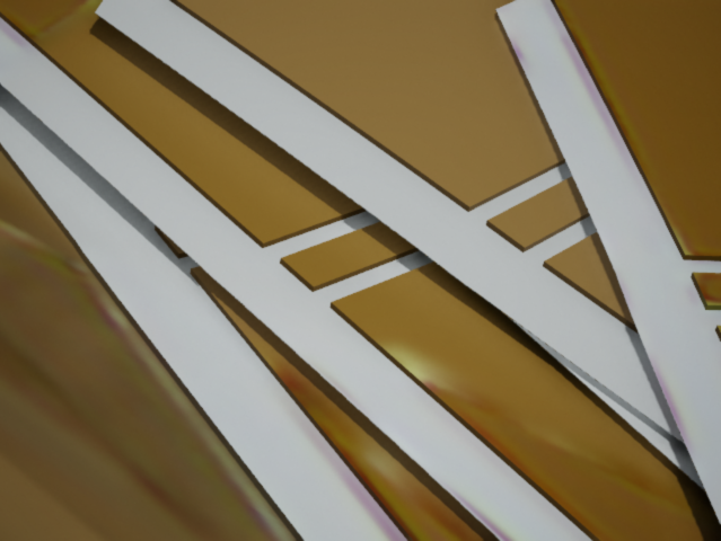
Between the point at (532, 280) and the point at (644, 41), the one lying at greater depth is the point at (644, 41).
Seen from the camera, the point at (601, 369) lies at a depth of 384 mm.
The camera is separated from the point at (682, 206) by 422 mm.
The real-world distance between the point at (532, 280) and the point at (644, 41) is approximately 104 mm.
